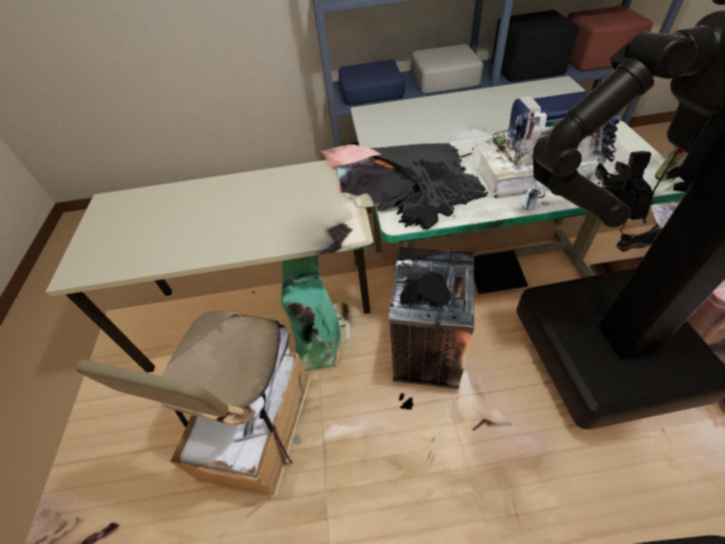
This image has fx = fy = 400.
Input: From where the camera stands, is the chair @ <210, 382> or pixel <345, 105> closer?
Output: Closer: the chair @ <210, 382>
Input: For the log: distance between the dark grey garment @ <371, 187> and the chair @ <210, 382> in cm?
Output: That's roughly 93 cm.
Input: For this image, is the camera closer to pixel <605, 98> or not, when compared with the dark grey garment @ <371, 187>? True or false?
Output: true
